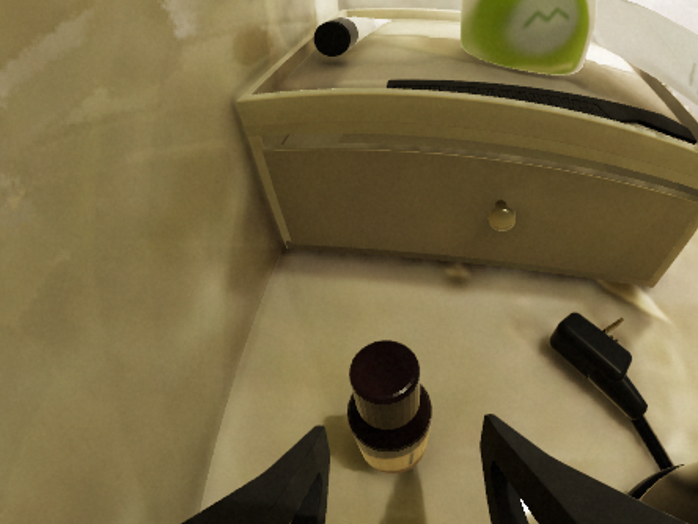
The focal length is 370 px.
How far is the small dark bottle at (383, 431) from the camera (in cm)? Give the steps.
True size ≈ 2.8 cm
Edge pixels: (354, 435), (430, 426)
Size in the image = sqrt((430 - 354)^2 + (435 - 426)^2) = 77 px
Depth = focal length * true size / size in the image = 370 * 2.8 / 77 = 13.5 cm
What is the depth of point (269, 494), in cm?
6.5
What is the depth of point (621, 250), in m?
0.19
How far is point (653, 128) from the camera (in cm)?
15.3
